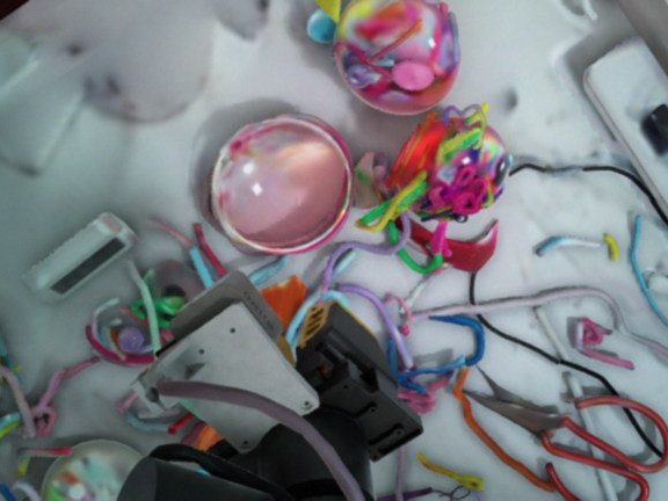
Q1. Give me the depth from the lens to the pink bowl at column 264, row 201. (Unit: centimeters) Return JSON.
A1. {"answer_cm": 79.7}

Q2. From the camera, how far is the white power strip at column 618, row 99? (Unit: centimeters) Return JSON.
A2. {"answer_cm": 75.2}

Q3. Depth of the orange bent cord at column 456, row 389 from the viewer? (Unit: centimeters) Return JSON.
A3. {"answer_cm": 77.6}

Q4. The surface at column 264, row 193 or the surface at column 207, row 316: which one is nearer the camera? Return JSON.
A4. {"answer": "surface at column 207, row 316"}

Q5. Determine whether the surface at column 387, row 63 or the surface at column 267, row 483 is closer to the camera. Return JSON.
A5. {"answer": "surface at column 267, row 483"}

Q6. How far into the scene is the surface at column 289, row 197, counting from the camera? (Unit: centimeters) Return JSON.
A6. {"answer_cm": 79.8}

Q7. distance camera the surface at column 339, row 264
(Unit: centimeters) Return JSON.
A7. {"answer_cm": 79.1}

